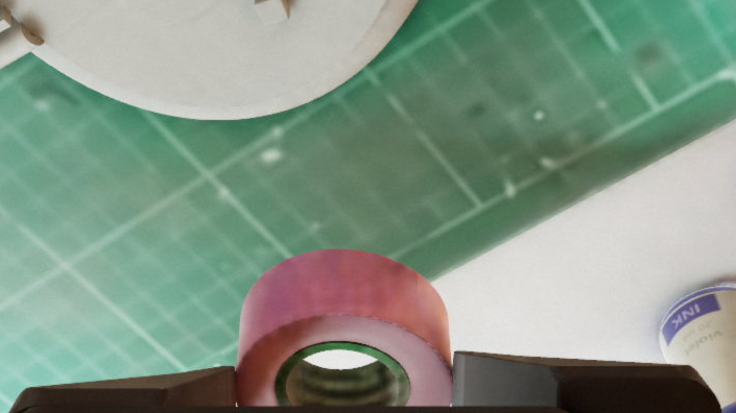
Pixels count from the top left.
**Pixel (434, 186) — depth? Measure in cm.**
29 centimeters

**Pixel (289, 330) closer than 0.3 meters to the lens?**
yes

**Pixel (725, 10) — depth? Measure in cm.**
26 centimeters

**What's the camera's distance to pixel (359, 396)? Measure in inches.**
9 inches

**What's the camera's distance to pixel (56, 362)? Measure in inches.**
13 inches

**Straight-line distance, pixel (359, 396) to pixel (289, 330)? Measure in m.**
0.03 meters

